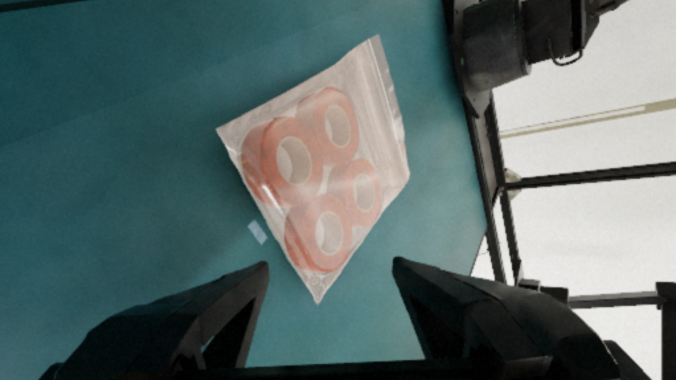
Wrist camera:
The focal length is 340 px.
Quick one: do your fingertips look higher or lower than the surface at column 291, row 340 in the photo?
The fingertips are higher in the photo.

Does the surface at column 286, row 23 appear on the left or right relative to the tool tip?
I'm going with left.

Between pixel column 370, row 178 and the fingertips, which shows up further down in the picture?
In the picture, the fingertips appear further down.

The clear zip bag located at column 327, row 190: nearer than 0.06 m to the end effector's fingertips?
no

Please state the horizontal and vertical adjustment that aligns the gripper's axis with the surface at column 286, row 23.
Shift 0.032 m to the left and 0.107 m up.

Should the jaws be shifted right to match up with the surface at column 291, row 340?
no

